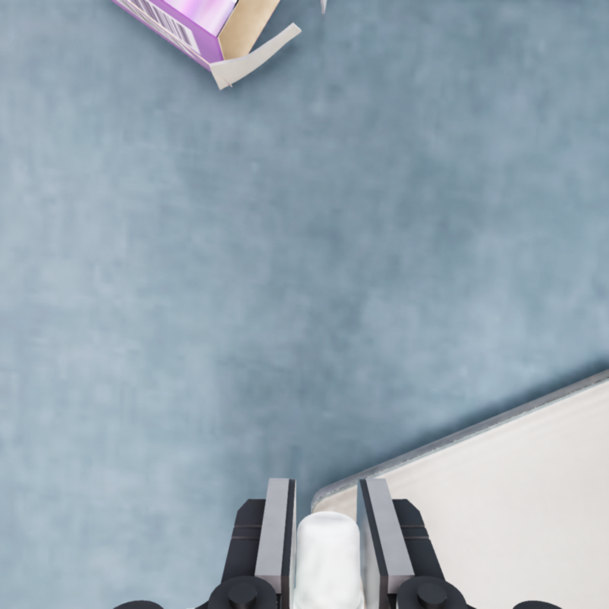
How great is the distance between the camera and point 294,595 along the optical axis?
0.426ft

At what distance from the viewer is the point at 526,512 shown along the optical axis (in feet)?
0.749

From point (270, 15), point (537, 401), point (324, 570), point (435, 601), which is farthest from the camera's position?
point (537, 401)

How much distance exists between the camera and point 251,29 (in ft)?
0.661

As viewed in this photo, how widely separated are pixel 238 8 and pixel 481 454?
19.8cm

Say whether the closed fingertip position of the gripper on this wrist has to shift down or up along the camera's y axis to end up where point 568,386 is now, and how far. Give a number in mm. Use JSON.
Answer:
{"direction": "up", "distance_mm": 21}

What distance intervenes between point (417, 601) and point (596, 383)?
16.1cm

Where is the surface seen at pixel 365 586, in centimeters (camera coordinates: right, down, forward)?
(1.4, 6.5, 12.4)

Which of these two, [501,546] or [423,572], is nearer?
[423,572]

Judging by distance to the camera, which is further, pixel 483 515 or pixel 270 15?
pixel 483 515

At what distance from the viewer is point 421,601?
0.307ft

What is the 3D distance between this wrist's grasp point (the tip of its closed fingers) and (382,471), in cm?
9.9

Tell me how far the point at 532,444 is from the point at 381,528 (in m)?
0.132

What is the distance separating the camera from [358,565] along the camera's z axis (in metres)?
0.126

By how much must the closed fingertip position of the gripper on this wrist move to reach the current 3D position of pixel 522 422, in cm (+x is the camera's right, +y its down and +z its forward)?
(8.3, -0.7, 8.7)

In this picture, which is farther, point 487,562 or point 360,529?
point 487,562

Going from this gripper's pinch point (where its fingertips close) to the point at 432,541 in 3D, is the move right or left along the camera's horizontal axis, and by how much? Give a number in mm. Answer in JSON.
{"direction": "right", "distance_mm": 49}

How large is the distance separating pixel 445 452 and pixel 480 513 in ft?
0.104

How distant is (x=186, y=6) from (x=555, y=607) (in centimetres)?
17.6

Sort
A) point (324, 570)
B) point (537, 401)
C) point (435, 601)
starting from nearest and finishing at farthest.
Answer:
point (435, 601) → point (324, 570) → point (537, 401)

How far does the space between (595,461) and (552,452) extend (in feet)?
0.061

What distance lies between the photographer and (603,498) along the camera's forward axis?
8.95 inches

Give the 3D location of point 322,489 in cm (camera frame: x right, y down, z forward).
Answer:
(0.8, 8.1, 23.5)

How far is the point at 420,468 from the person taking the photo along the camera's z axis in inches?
8.85

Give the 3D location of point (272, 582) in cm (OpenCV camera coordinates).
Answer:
(-0.6, 5.3, 10.3)

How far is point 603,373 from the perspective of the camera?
0.225 metres

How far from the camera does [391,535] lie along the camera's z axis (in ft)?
0.374
